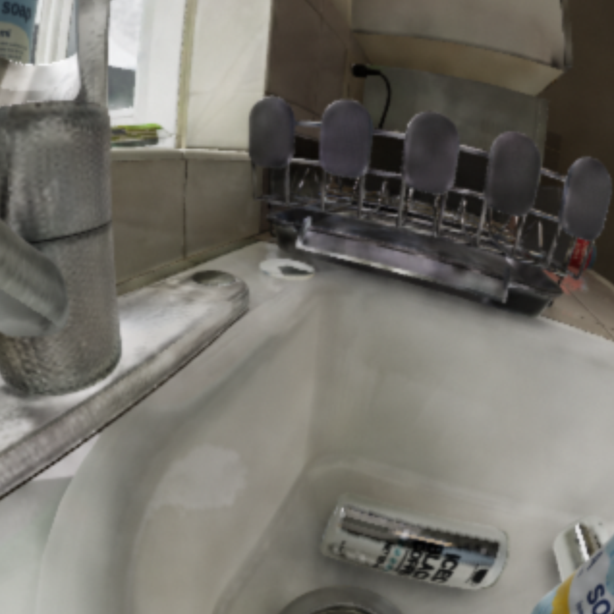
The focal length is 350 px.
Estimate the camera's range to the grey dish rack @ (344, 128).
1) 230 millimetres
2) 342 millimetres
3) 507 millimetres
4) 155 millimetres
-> 1
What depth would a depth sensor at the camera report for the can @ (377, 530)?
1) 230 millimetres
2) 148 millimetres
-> 1
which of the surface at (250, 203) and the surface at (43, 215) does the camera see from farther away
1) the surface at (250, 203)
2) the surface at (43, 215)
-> 1
